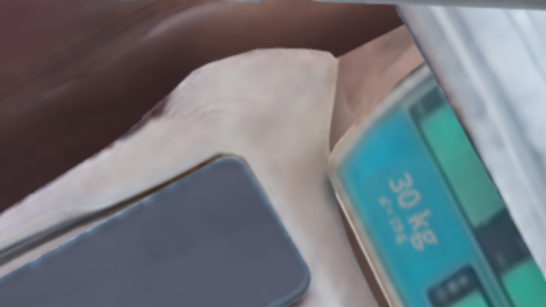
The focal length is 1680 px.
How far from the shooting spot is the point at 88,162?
0.777 metres

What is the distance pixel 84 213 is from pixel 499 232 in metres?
0.187

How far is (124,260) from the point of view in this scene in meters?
0.749

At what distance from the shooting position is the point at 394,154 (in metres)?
0.764

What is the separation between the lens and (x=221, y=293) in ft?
2.438

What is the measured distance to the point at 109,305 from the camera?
74.2cm

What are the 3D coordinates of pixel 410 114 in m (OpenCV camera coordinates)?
(0.062, -0.018, 0.760)

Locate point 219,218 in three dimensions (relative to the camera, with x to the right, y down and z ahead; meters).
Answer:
(-0.024, 0.029, 0.755)

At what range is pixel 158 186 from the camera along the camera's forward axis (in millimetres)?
761

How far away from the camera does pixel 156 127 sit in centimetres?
77.7

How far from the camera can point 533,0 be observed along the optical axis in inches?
15.20

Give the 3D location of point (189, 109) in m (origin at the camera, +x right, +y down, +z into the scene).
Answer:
(-0.039, -0.020, 0.779)

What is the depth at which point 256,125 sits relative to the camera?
30.81 inches
